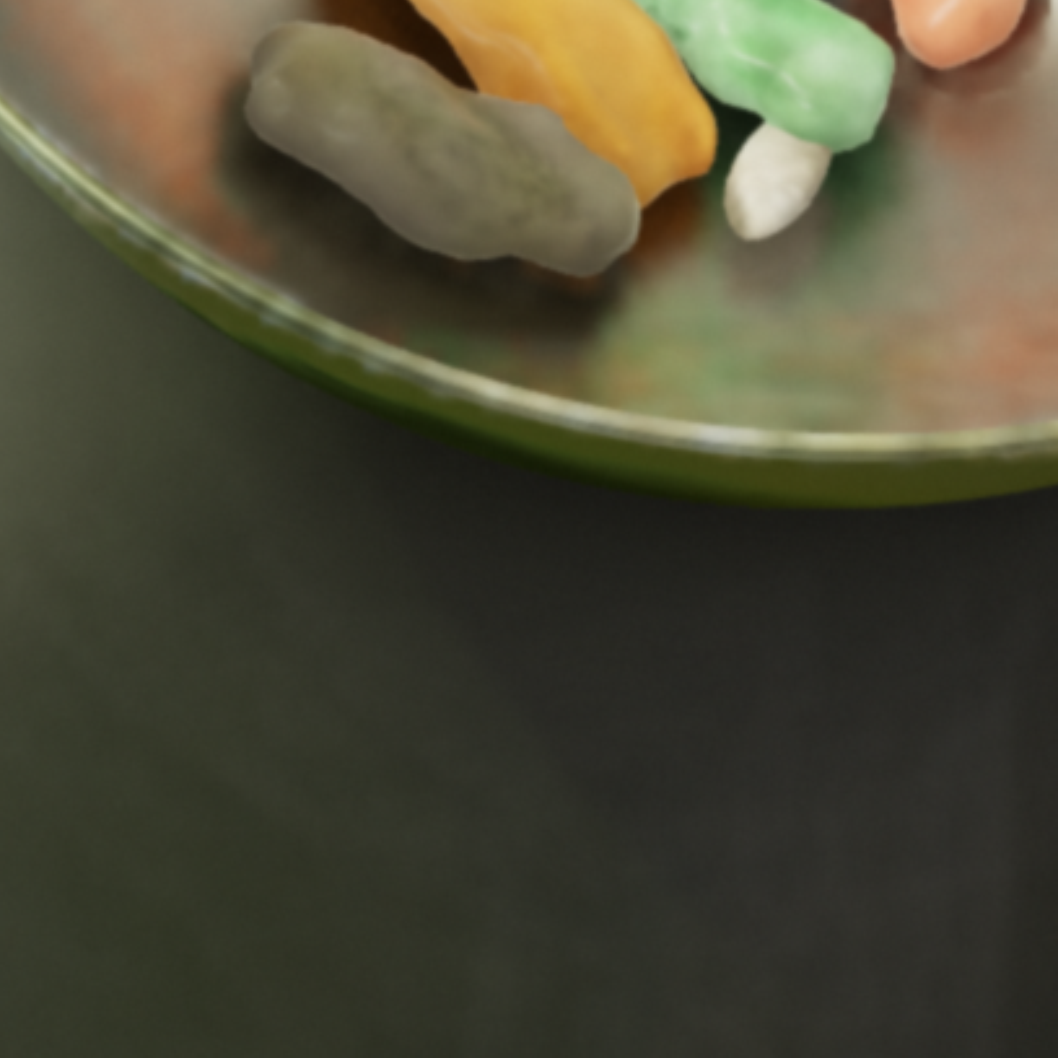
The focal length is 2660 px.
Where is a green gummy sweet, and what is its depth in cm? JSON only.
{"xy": [737, 50], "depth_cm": 18.6}
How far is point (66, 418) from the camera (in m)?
0.19
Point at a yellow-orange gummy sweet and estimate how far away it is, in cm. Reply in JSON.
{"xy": [626, 92], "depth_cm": 18.4}
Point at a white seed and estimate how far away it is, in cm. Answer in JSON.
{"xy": [781, 164], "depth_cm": 18.4}
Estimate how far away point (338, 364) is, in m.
0.13
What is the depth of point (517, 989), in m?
0.18
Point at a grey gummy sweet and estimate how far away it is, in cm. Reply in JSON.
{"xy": [431, 128], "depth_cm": 17.3}
